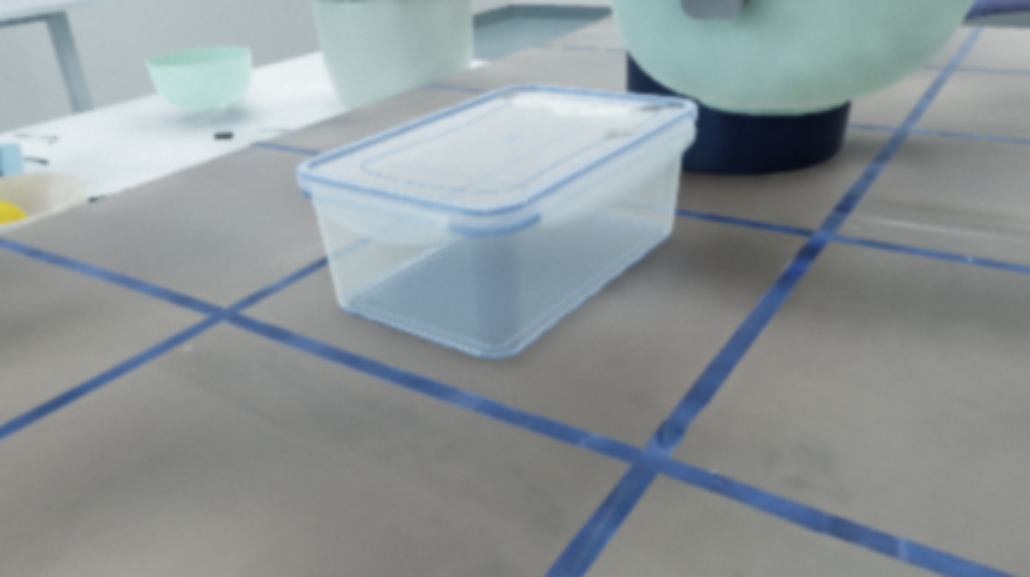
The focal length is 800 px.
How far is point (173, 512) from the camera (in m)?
0.284
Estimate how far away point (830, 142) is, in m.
0.559
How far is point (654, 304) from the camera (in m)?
0.400
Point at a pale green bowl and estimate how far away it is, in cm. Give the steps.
Location: (220, 71)
Opposite edges: (151, 78), (251, 78)
Size in the image = 251 - 151 = 100 px
Real size ~ 13.7 cm
Distance from the camera = focal length * real size / size in the image = 800 * 13.7 / 100 = 109.6 cm
